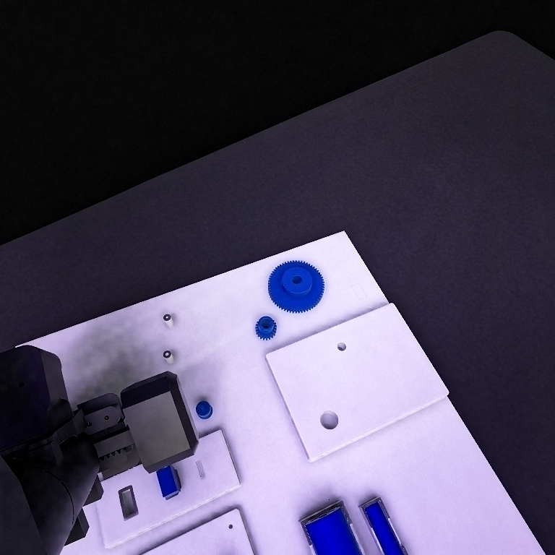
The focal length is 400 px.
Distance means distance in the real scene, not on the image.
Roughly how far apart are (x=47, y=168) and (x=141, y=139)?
22.8cm

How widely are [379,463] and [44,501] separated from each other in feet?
0.909

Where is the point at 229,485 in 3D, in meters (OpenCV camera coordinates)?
(-0.042, 0.180, 0.350)

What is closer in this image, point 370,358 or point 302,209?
point 370,358

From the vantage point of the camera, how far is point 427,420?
389mm

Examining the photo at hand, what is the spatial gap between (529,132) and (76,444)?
69.0 centimetres

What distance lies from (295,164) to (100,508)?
0.448 m

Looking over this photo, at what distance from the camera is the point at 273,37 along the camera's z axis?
39.32 inches

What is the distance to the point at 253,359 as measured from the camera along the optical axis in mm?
414

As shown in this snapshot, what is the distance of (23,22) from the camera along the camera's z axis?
2.231 ft

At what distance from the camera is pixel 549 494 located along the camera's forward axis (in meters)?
0.366

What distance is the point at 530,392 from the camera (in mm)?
411

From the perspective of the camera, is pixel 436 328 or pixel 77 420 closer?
pixel 77 420

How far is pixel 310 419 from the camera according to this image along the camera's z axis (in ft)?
1.225

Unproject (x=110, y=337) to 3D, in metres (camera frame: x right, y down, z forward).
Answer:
(-0.174, 0.063, 0.421)

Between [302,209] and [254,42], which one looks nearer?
[302,209]

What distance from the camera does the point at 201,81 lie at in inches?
38.65
